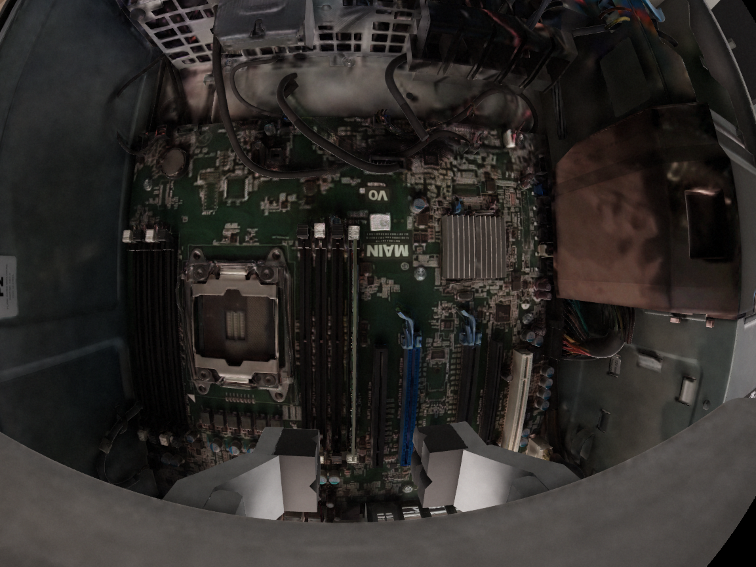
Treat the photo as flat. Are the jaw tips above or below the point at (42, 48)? The jaw tips appear below the point at (42, 48) in the photo.
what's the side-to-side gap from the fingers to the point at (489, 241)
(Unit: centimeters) It's 9.1 centimeters right.
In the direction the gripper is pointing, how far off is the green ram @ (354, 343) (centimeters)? That'd be 9.2 centimeters.
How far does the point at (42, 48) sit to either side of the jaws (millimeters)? Looks like 168 millimeters left.
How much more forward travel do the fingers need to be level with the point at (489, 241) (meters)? 0.117 meters in the pointing direction.
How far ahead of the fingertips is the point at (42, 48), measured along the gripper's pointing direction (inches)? 0.4 inches.
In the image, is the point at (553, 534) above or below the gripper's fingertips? In the image, the point at (553, 534) is below the gripper's fingertips.
